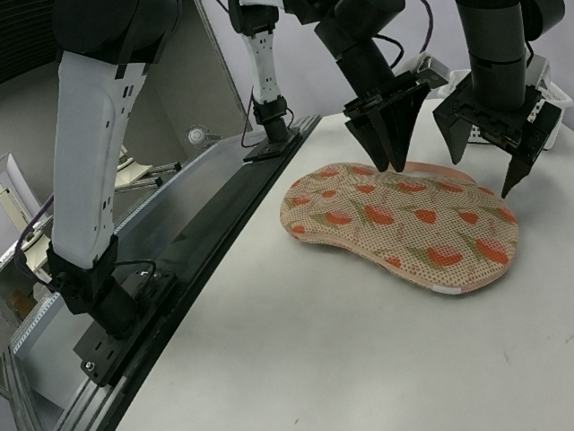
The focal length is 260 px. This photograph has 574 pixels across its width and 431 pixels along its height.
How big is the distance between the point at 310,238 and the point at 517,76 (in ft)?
0.921

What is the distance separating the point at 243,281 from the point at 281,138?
19.31 inches

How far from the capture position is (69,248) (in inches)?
7.47

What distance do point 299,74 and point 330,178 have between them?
71.1 centimetres

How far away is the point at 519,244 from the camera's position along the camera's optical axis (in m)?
0.206

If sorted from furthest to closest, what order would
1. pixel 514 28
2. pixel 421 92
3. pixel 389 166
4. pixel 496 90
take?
pixel 389 166 → pixel 421 92 → pixel 496 90 → pixel 514 28

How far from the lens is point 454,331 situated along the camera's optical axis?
0.574ft

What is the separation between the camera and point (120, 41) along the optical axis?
109 millimetres

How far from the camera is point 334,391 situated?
0.175 meters

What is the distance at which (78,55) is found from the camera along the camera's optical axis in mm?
109

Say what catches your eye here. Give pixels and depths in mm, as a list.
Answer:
- pink case [461,223]: 227 mm

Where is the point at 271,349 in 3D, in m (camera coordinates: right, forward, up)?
(-0.015, 0.227, -0.127)

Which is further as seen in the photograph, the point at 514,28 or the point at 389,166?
the point at 389,166

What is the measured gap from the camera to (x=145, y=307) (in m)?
0.306

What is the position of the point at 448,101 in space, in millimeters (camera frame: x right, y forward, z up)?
(183, 239, 128)

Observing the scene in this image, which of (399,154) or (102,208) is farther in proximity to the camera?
(399,154)

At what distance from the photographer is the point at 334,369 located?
191mm

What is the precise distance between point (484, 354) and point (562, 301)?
0.101 meters
